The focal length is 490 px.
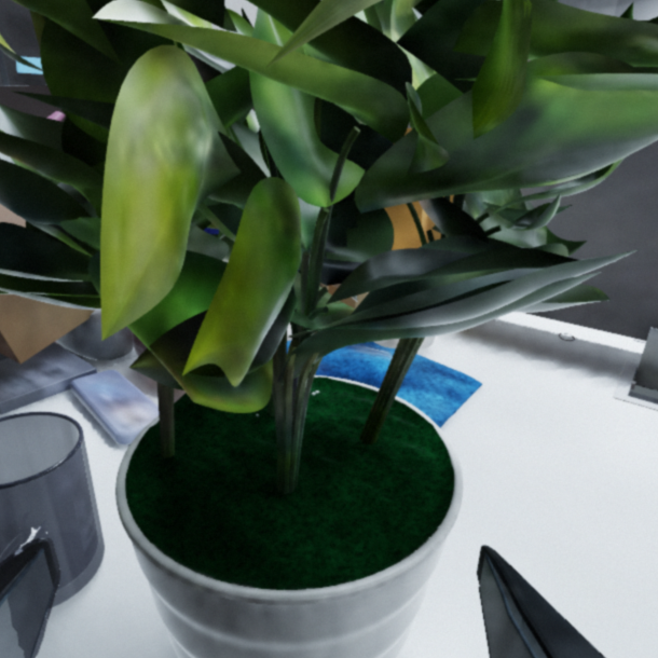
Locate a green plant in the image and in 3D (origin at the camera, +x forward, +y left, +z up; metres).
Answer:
(284, 496), at (0.209, 0.019, -0.072)

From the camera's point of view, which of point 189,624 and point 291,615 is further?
point 189,624

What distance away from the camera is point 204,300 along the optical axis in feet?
0.498

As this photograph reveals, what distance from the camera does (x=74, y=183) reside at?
16.3 cm

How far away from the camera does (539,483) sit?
1.378 ft

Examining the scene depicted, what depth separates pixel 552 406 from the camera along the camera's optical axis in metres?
0.539

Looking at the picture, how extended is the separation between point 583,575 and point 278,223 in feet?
1.156

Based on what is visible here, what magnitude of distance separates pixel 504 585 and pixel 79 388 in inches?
20.53

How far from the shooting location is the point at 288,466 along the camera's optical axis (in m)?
0.202

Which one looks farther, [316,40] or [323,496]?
[323,496]

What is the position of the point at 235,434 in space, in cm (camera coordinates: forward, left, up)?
(25.1, 4.8, -5.4)

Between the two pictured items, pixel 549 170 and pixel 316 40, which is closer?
pixel 316 40

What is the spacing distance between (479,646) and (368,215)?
0.260 m

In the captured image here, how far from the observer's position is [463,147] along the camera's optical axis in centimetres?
10.9

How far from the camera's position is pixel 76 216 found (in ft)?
0.487

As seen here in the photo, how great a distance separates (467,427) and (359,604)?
34.8 cm

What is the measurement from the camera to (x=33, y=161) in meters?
0.149

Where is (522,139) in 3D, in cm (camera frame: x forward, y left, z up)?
(11.2, -4.4, 4.3)
